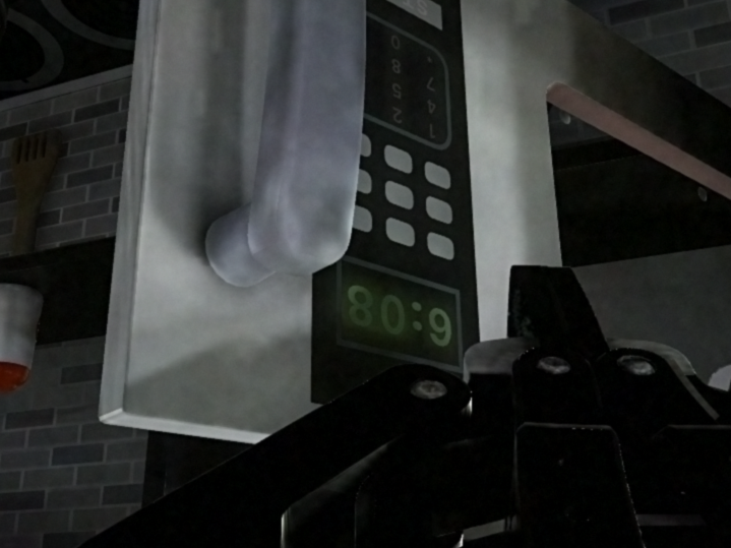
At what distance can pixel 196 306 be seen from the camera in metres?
0.16

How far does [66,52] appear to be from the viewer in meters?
0.65

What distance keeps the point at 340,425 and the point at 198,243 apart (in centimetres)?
6.2

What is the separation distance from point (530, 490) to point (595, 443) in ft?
0.04

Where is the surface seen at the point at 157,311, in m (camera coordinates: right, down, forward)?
(-0.035, 0.006, 0.151)

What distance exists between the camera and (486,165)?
0.22 m

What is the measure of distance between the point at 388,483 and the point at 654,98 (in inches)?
8.36

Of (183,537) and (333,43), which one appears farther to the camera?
(333,43)

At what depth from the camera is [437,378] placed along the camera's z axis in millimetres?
121

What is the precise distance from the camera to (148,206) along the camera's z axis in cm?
15.6

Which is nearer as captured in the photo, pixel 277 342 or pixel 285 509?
pixel 285 509

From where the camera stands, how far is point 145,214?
155mm

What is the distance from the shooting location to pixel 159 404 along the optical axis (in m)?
0.15

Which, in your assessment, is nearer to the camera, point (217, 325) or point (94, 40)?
point (217, 325)

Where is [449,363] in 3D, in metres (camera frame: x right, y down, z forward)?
(0.018, 0.020, 0.194)

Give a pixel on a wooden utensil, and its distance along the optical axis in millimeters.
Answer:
[37,172], 679 millimeters

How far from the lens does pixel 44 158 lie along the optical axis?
0.68m

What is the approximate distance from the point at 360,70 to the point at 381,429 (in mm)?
74
